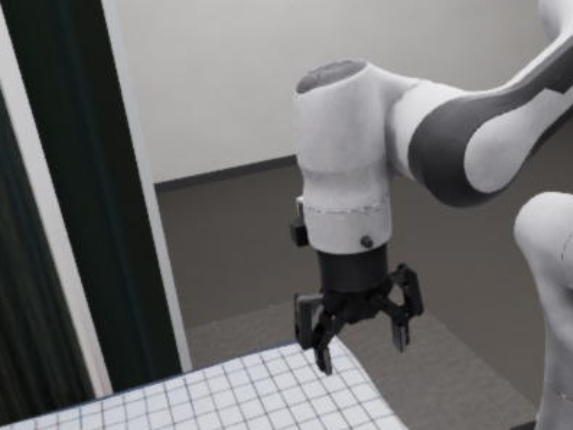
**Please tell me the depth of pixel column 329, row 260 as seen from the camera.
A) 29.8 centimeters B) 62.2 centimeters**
B

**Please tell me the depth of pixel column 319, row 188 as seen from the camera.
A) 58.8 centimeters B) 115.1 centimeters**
A

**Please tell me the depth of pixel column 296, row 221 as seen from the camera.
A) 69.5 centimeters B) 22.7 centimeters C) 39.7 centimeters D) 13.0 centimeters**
A

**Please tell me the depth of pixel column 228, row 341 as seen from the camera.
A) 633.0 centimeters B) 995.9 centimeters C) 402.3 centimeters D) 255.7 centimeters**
D

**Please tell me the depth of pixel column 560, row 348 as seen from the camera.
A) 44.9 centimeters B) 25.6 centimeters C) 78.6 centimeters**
C

